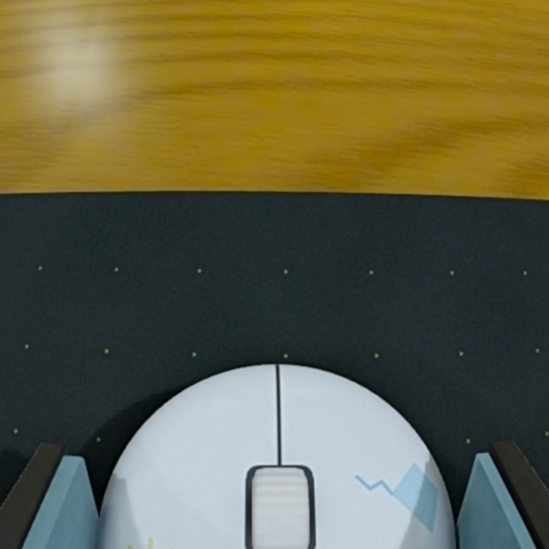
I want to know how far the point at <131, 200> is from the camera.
About 13.2 cm.
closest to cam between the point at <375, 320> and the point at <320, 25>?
The closer one is the point at <375, 320>.
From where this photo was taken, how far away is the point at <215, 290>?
It's 12.3 cm away.
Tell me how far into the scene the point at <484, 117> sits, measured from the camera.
Its depth is about 14.8 cm.
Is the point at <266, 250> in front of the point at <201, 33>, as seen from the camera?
Yes.
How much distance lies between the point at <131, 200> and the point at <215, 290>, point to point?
roughly 3.3 cm
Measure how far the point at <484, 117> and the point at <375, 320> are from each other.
My estimate is 7.4 cm.
